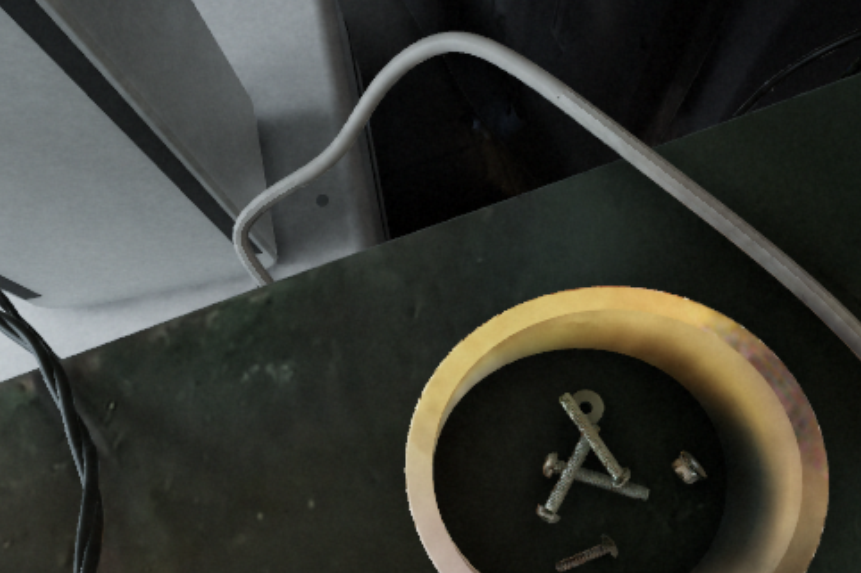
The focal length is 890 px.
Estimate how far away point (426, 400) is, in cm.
19.8
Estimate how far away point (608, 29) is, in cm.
75.1
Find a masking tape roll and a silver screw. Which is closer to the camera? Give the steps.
Masking tape roll: pixel (781, 463), depth ≈ 20.2 cm
Silver screw: pixel (572, 409), depth ≈ 23.1 cm
Depths: 20.2 < 23.1
Closer: masking tape roll
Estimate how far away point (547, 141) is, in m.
1.000
